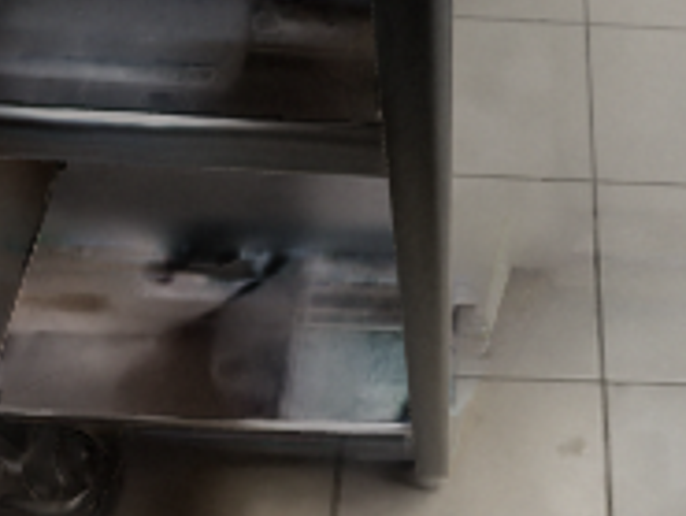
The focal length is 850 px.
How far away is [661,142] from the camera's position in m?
1.160

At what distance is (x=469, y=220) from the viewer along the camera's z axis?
3.673ft

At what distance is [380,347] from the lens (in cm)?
87.3

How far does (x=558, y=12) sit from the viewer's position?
1.319 meters

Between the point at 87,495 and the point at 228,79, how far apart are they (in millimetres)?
597

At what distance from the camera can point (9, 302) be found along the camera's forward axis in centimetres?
112.1

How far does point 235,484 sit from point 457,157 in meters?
0.526

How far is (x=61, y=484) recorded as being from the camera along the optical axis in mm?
959

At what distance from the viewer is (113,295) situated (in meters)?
0.945

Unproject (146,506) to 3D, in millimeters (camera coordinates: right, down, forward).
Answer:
(-206, 272, 955)

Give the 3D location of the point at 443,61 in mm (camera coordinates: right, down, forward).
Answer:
(50, -92, 411)

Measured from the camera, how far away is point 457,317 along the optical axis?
3.415 feet

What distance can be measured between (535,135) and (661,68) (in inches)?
9.32

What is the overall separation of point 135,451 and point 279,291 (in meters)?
0.254

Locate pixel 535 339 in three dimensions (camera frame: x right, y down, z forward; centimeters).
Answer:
(23.7, 9.9, 101.1)

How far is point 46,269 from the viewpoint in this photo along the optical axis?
0.972 m
